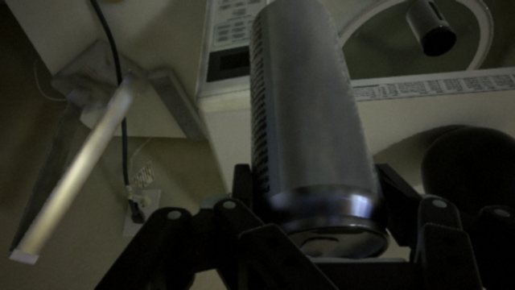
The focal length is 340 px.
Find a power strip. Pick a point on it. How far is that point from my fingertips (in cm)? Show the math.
Where the fingertips would meet: pixel (308, 177), depth ≈ 16.9 cm
Power strip: pixel (189, 122), depth ≈ 78.8 cm
Ahead = object depth - fingertip depth = 78.8 - 16.9 = 61.9 cm
Right of the fingertips ≈ -18.5 cm
Down from the fingertips ≈ -6.8 cm
Distance = √(ahead² + right² + down²) = √(61.9² + (-18.5)² + (-6.8)²) = 65.0 cm
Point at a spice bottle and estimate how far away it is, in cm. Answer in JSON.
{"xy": [418, 10], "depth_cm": 51.1}
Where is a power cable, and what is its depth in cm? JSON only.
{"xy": [105, 26], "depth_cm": 57.2}
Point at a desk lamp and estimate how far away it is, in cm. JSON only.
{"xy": [51, 188], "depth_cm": 56.7}
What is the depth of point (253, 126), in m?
0.165
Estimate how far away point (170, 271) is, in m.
0.112
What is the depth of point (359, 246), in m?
0.147
